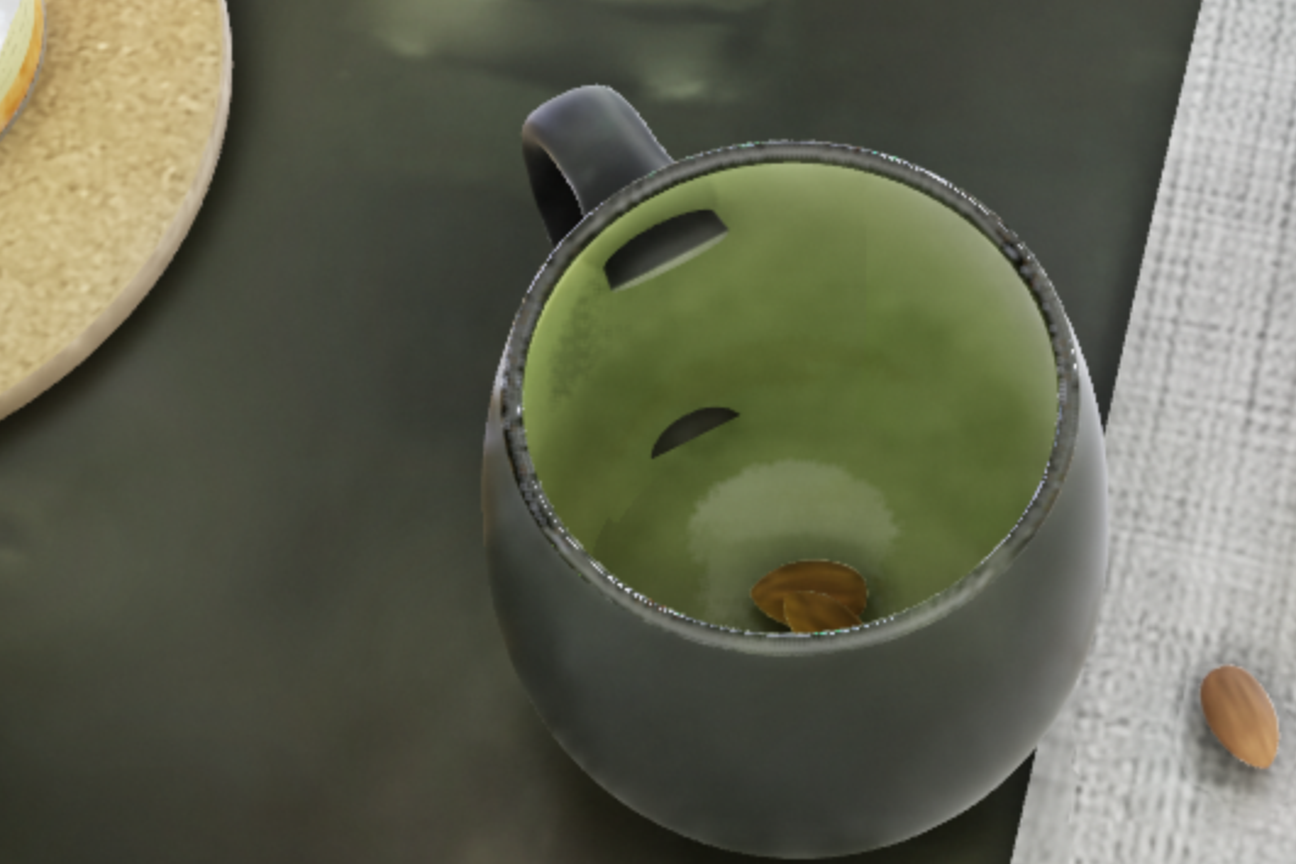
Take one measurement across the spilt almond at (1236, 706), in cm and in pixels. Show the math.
Actual span ≈ 2.0 cm
Endpoints: (1216, 666), (1266, 767)
Span in the image = √((1266 − 1216)² + (767 − 666)²) = 113 px
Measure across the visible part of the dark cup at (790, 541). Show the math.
Actual span ≈ 11.6 cm
Endpoints: (752, 854), (840, 144)
Span in the image = √((840 − 752)² + (854 − 144)²) = 715 px
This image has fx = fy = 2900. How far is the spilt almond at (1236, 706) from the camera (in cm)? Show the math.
Depth = focal length × actual span ÷ span in the image = 2900 × 2.0 ÷ 113 = 51.3 cm
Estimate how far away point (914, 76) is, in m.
0.599
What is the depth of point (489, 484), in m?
0.462
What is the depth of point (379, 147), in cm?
60.3
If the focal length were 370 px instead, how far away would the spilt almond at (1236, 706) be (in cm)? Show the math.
Depth = focal length × actual span ÷ span in the image = 370 × 2.0 ÷ 113 = 6.5 cm
